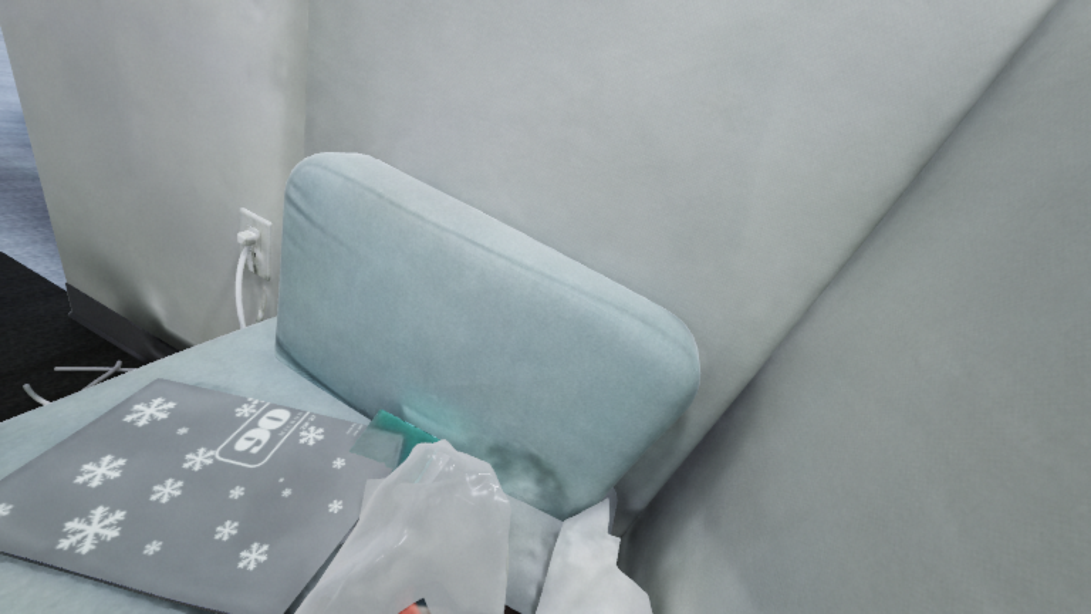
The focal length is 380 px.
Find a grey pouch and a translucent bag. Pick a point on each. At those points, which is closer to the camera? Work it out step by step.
Grey pouch: at (219, 479), depth: about 34.0 cm
Translucent bag: at (465, 532), depth: about 28.1 cm
Depths: 28.1 < 34.0
Closer: translucent bag
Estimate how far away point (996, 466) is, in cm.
16.5
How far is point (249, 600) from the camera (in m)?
0.283
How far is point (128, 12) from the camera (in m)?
0.605
